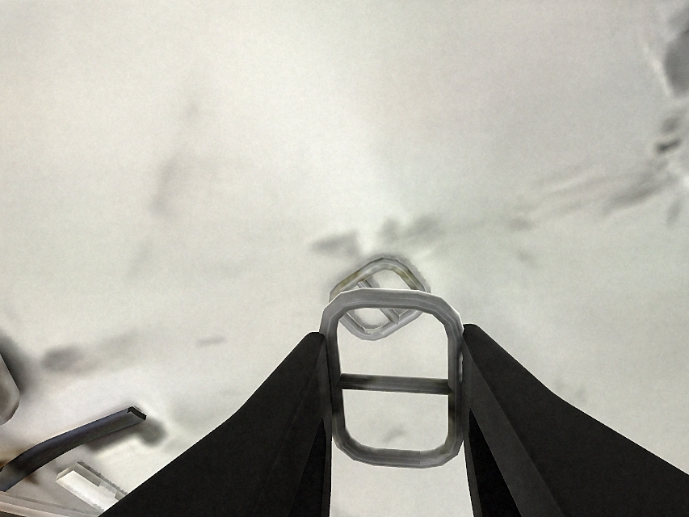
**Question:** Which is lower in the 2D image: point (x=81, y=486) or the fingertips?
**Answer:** point (x=81, y=486)

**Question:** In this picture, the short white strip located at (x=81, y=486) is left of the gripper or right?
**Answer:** left

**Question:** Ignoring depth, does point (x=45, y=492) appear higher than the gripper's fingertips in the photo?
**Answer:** no

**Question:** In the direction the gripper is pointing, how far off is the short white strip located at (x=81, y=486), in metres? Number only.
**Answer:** 0.041

